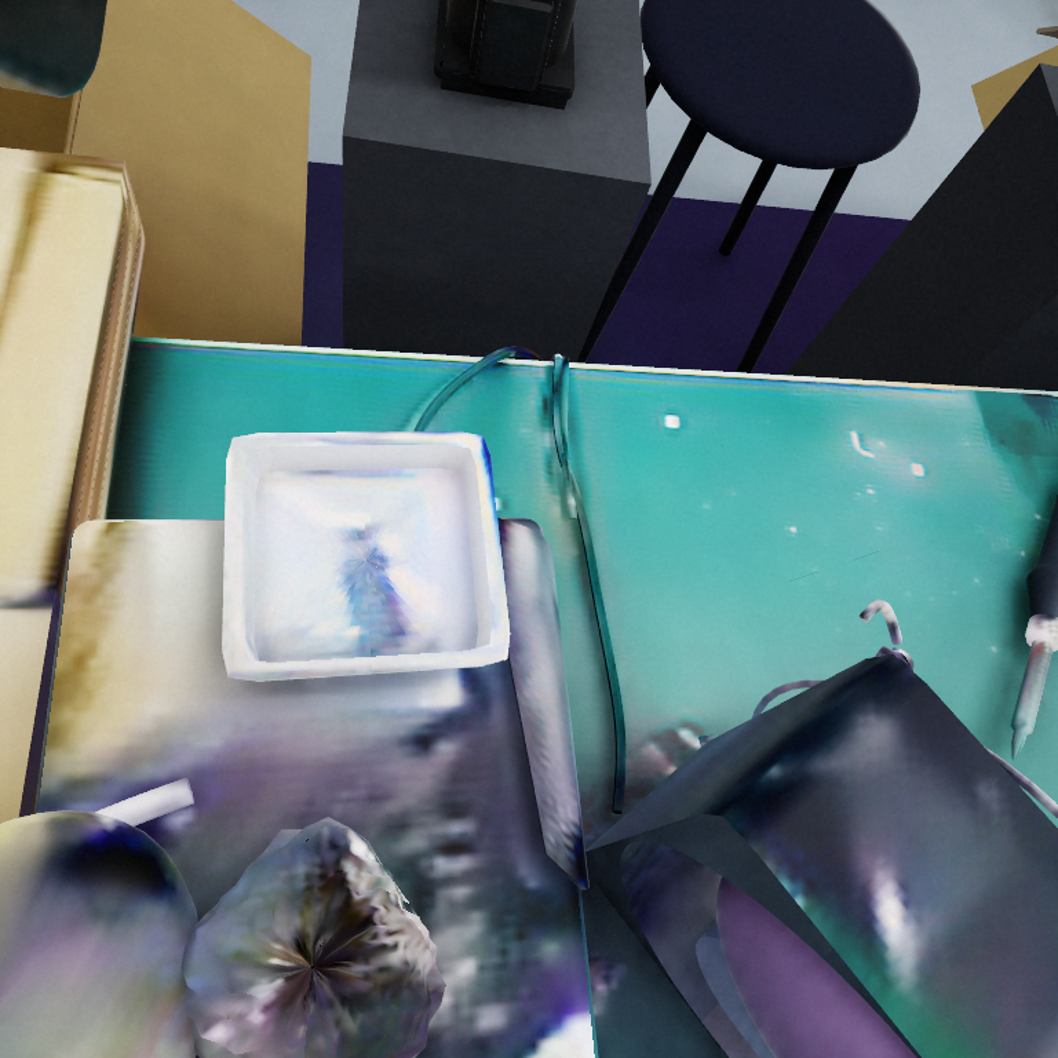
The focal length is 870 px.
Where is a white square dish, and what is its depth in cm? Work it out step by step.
Pixel: (398, 506)
Endpoints: (224, 557), (501, 555)
Span in the image = sqrt((501 - 224)^2 + (557 - 555)^2) = 277 px
Real span ≈ 6.1 cm
Distance = focal length * real span / span in the image = 870 * 6.1 / 277 = 19.2 cm
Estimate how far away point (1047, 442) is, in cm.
38.0
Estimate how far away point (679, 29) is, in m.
0.881
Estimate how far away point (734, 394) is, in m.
0.358
